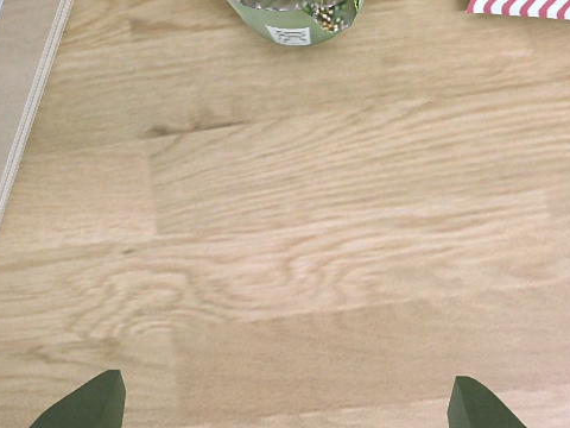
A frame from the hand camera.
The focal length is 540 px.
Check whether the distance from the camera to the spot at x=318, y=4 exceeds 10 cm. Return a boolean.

True

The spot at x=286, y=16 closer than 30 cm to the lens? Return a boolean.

True

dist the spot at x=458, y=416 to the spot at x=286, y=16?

Around 15.8 cm.

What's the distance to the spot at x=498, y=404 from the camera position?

Close to 12.0 cm.

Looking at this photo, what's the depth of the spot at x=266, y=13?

About 21.3 cm.

